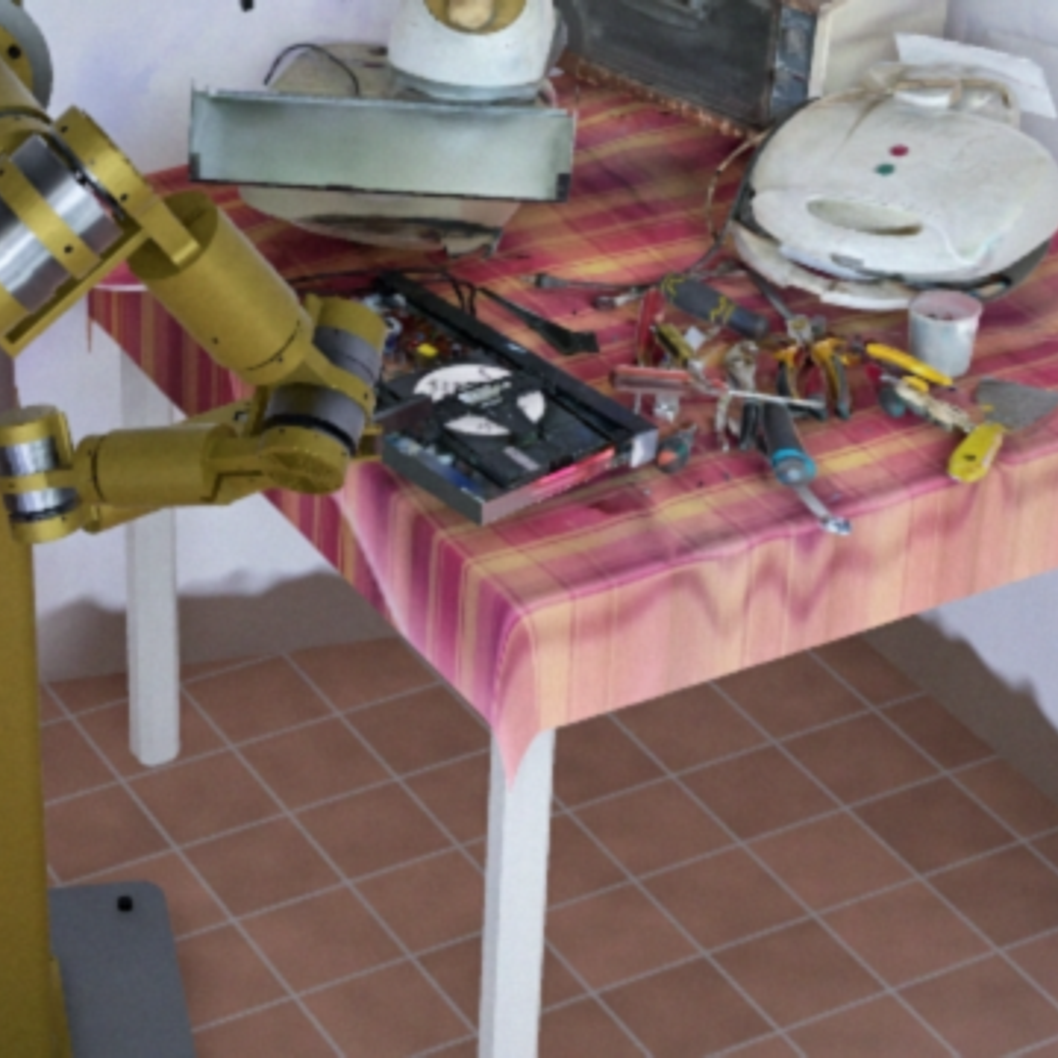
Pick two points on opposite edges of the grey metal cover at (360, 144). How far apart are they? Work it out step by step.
Physical size: about 38.3 cm
Edge pixels: (188, 131), (572, 161)
Apparent size = sqrt((572 - 188)^2 + (161 - 131)^2) = 385 px
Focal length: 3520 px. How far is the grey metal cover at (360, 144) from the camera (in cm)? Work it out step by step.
Distance = focal length * physical size / apparent size = 3520 * 38.3 / 385 = 350.2 cm
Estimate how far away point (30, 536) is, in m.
2.920
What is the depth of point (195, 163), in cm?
340.4
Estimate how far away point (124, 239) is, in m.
2.618
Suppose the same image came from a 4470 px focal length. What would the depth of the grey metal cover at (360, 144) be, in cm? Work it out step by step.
Distance = focal length * physical size / apparent size = 4470 * 38.3 / 385 = 444.7 cm
